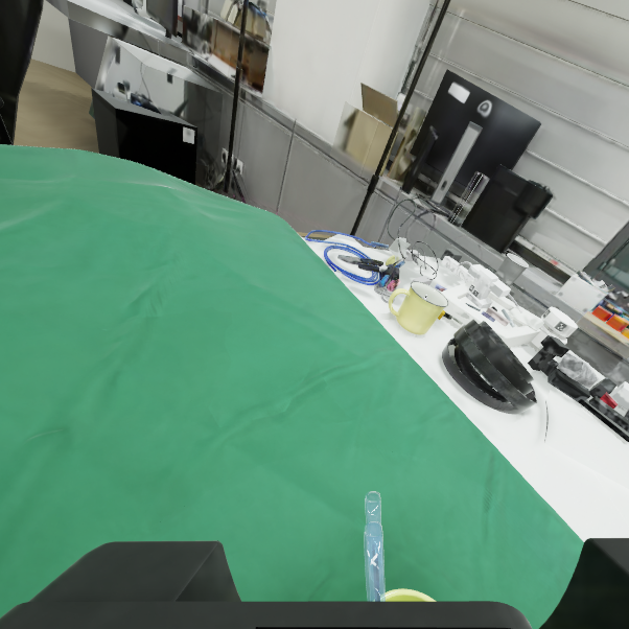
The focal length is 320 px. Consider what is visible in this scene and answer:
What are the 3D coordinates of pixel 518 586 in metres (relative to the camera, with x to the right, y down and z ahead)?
(0.227, 0.300, 0.247)

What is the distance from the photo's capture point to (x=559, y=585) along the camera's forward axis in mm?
256

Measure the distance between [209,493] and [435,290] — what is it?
64.0cm

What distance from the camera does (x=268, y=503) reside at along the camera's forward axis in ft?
0.891

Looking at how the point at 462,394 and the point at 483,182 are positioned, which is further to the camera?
the point at 483,182

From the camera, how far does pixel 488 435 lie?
0.487 meters

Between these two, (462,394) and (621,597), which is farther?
(462,394)

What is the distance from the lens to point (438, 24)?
1452mm

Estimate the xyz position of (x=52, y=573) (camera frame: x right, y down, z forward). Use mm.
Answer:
(-176, 183, 203)

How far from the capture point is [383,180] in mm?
1893

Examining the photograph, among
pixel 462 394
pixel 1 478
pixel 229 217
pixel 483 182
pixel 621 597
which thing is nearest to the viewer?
pixel 621 597

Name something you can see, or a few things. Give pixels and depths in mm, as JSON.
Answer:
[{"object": "scissors", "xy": [371, 545], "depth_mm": 117}, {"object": "pale yellow mug", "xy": [421, 310], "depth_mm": 676}]

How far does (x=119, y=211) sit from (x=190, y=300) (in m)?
0.224

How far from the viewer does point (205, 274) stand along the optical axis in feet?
1.939

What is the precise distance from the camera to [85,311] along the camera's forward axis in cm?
43.4

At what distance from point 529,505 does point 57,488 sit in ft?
1.738

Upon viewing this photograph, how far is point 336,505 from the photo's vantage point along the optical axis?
281 mm

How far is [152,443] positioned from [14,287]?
26.2cm
